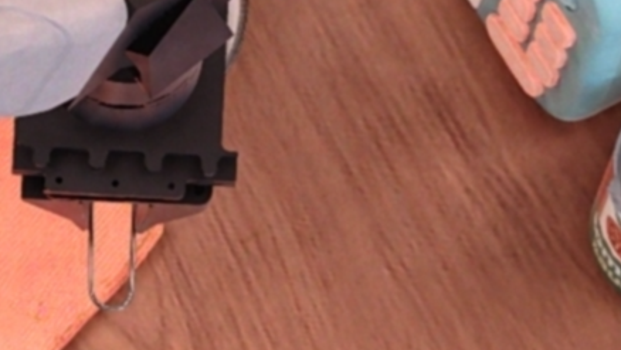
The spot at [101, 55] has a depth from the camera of 155 centimetres.
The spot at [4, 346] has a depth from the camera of 186 centimetres.
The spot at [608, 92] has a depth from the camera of 185 centimetres.
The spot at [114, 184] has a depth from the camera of 174 centimetres.
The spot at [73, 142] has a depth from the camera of 173 centimetres.
